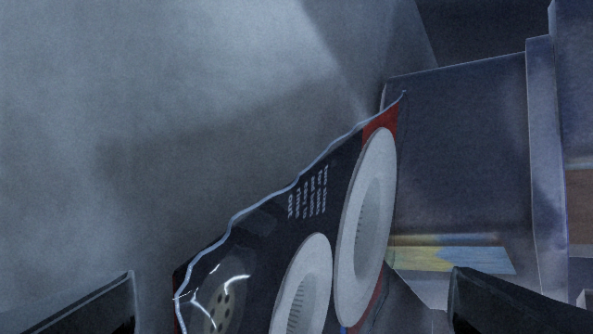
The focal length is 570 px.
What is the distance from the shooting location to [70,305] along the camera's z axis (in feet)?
0.323

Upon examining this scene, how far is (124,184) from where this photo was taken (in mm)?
182

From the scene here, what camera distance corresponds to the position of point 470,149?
0.380 m

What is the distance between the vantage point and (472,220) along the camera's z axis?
0.356 meters

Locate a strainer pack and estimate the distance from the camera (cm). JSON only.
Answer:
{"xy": [308, 279], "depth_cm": 22.7}

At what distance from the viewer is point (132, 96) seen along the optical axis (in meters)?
0.187

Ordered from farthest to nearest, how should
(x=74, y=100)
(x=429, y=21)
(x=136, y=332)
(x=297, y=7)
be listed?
(x=429, y=21) > (x=297, y=7) > (x=74, y=100) > (x=136, y=332)

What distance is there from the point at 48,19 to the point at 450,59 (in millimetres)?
568

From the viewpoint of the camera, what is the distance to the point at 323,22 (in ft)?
1.135

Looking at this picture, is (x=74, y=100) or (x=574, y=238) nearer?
(x=74, y=100)

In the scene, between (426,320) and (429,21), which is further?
(429,21)

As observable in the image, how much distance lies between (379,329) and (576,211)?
16.6 centimetres

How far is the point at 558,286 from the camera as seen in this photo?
403 millimetres

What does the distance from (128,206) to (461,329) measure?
109mm

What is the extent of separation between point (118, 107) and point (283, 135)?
0.389ft

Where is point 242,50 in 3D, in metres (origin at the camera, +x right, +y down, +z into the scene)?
(-0.024, -0.052, 0.254)

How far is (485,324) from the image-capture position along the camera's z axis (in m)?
0.106

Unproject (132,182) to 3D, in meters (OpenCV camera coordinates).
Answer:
(-0.054, 0.005, 0.185)
